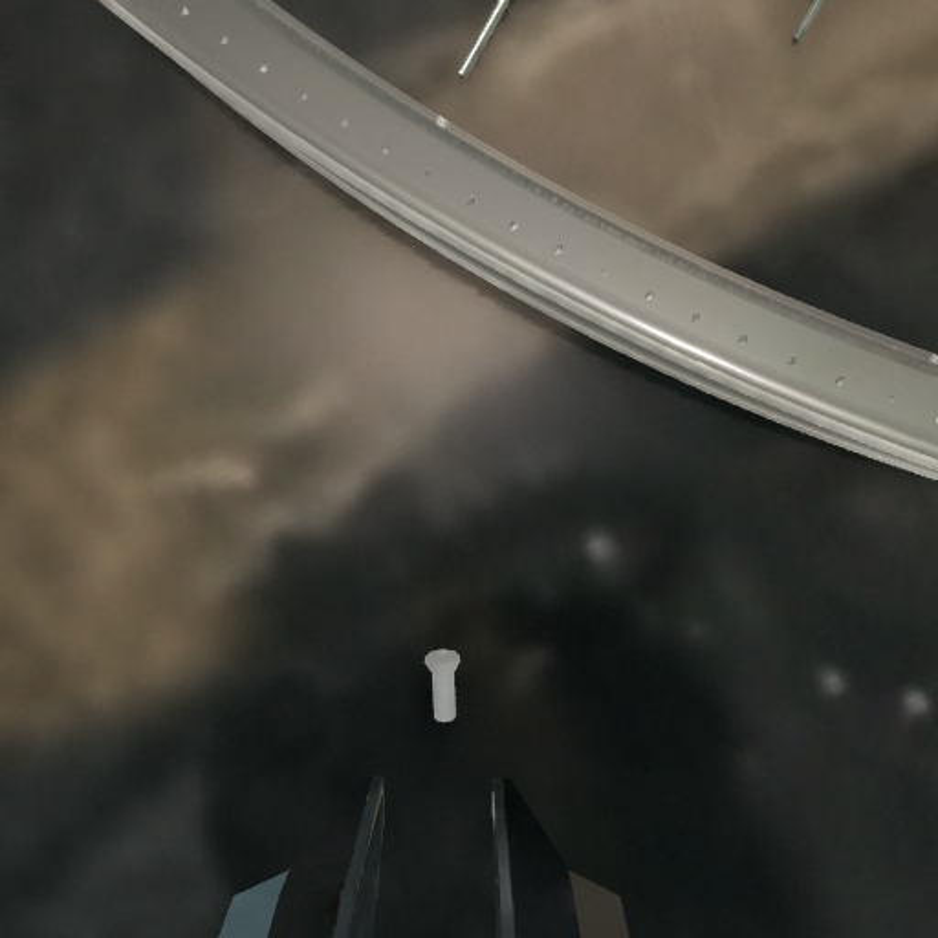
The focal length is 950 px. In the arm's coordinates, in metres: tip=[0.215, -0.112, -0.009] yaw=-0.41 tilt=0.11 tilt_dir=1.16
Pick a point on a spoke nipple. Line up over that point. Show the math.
Spoke nipple: at (444, 676)
Going straight down, the gripper lands at: (444, 708)
Offset right in the picture ~ 0.000 m
Offset up in the picture ~ 0.007 m
Picture right, in the arm's axes = (cos(yaw), sin(yaw)) = (cos(-0.41), sin(-0.41)) = (0.917, -0.399)
Picture up, in the arm's axes = (-sin(yaw), cos(yaw)) = (0.399, 0.917)
Move = offset right * picture right + offset up * picture up = 0.000 * (0.917, -0.399) + 0.007 * (0.399, 0.917) = (0.003, 0.006) m
New position = tip + move = (0.215, -0.112) + (0.003, 0.006) = (0.218, -0.106) m
Distance to move = sqrt(0.003**2 + 0.006**2) = 0.007 m
Lined up to begin with (within 0.02 m)? 0.007 < 0.02, so yes
